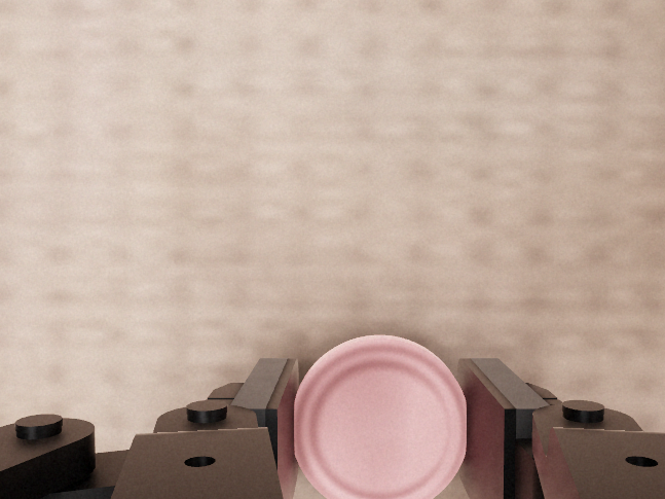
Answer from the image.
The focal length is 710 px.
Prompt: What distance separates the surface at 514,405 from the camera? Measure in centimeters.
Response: Around 9.6 cm.

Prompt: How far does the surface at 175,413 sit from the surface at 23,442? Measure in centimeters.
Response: Looks like 1.8 cm.

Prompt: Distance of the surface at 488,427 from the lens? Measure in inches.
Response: That's 4.1 in.

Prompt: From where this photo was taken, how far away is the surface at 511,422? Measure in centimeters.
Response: The depth is 9.5 cm.

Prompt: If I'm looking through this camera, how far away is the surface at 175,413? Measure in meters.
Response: Somewhere near 0.090 m.

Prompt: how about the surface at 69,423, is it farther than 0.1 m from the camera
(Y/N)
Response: N.

